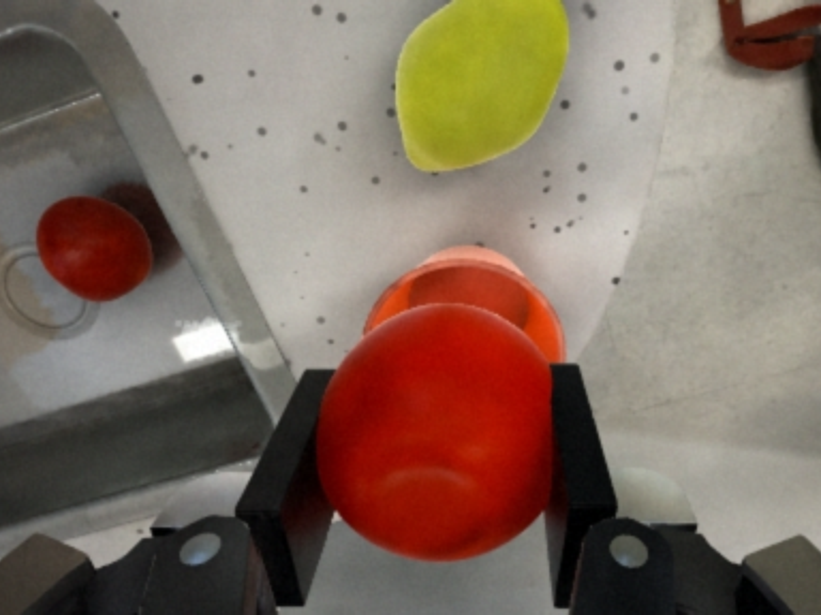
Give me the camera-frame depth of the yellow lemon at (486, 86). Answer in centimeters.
~14.0 centimeters

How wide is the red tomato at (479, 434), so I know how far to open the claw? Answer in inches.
~1.5 inches

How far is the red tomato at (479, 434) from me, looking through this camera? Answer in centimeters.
~8.5 centimeters

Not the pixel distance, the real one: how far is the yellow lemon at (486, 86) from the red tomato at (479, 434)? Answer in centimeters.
~9.1 centimeters

